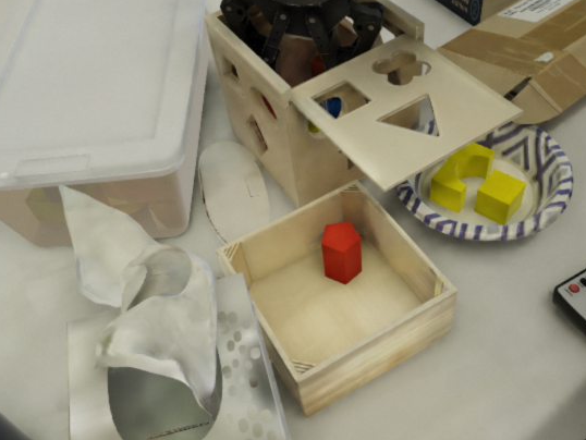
lens-to-wooden shape sorter cube seen at (397,89) distance	18.8 in.
the wooden shape sorter cube seen at (397,89) → the yellow cube seen at (497,207) length	5.5 in.
the yellow cube seen at (497,207) or the tissue seen at (179,284) farther away	The yellow cube.
lens-to-point at (558,21) distance	24.3 in.
3D distance between the tissue seen at (179,284) and the point at (558,21)	19.1 in.
the point at (554,402) camera range	17.5 in.
the point at (488,400) z distance from camera	17.7 in.
the point at (74,171) depth value	18.6 in.
